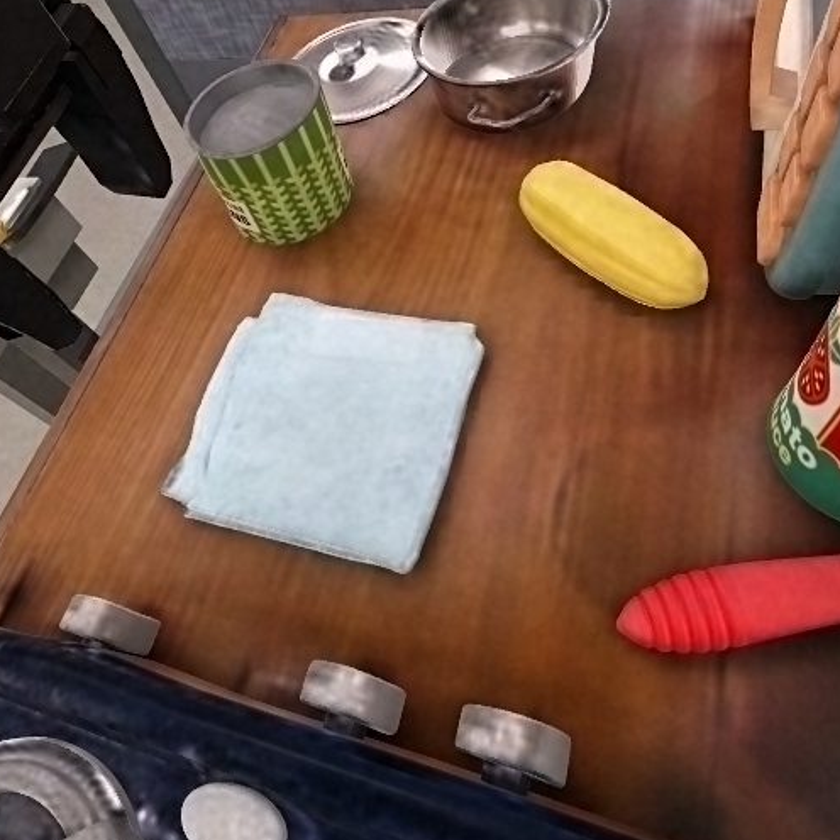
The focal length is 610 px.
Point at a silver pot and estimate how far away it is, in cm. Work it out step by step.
Pixel: (534, 41)
Edges: (425, 11), (589, 76)
Apparent span = √((589 − 425)² + (76 − 11)²) = 176 px
Physical span ≈ 9.1 cm
Distance from the camera = focal length × physical span ÷ apparent span = 610 × 9.1 ÷ 176 = 31.5 cm
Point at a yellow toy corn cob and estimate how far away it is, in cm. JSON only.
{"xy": [668, 259], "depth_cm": 21.7}
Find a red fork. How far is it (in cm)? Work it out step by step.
Pixel: (779, 586)
Edges: (781, 559), (795, 633)
Apparent span = √((795 − 781)² + (633 − 559)²) = 75 px
Physical span ≈ 2.0 cm
Distance from the camera = focal length × physical span ÷ apparent span = 610 × 2.0 ÷ 75 = 16.3 cm
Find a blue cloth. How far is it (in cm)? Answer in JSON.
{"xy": [359, 446], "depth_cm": 23.0}
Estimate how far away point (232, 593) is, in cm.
22.2
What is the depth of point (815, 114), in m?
0.169
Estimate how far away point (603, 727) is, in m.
0.177
